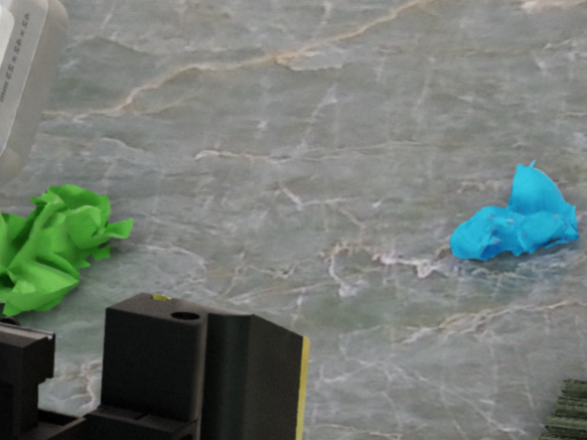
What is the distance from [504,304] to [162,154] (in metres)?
0.15

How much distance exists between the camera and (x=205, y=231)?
619 millimetres

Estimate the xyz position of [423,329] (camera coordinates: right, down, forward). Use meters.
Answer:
(0.039, 0.033, 0.561)

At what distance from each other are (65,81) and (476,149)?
17.0 centimetres

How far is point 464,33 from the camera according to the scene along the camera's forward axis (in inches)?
27.57

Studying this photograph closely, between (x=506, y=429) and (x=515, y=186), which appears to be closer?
(x=506, y=429)

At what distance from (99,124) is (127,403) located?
324 millimetres

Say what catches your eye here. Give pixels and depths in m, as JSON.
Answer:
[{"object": "small blue paper scrap", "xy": [527, 205], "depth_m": 0.591}, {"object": "green paper scrap", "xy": [26, 252], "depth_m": 0.593}]

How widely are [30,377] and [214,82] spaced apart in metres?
0.35

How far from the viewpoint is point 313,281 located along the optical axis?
58.8cm

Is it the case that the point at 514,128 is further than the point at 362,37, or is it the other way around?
the point at 362,37

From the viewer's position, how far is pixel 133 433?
1.190 feet

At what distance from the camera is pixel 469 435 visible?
0.52 metres

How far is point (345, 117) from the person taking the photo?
0.66m

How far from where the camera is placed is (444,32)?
70.3 centimetres

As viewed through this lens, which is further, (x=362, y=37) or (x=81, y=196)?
(x=362, y=37)

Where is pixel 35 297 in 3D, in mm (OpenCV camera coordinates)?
(-81, 24, 590)

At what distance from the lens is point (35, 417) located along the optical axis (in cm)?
35.7
